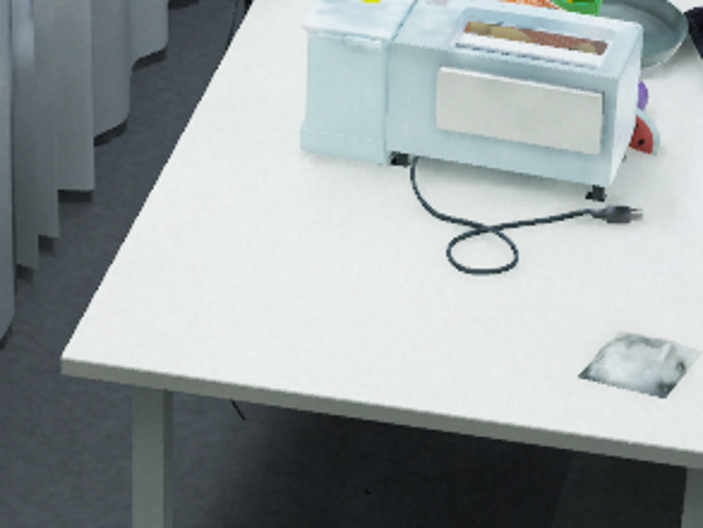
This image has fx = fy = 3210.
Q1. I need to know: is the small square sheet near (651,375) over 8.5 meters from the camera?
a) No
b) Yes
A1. a

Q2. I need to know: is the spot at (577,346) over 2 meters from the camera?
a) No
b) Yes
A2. b

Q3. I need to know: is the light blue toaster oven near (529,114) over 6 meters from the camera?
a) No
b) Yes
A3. a

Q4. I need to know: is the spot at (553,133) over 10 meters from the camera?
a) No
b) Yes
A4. a

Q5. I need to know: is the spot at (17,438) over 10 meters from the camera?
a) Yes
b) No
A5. b

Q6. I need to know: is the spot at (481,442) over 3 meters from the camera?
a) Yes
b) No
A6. a

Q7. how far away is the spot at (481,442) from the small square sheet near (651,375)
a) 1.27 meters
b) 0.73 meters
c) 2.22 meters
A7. a

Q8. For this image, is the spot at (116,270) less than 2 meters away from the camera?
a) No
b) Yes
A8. a

